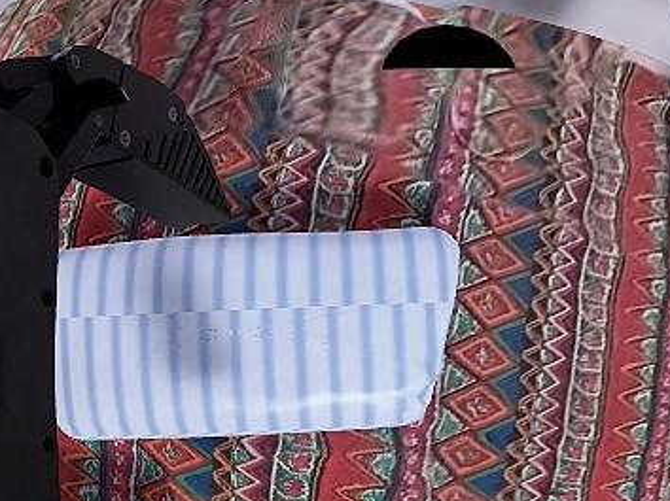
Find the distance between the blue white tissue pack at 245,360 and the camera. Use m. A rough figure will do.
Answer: 0.25 m
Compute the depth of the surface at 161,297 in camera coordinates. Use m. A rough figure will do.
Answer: 0.25 m
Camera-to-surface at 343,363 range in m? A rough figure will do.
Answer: 0.25 m
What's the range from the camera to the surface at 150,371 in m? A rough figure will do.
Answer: 0.25 m
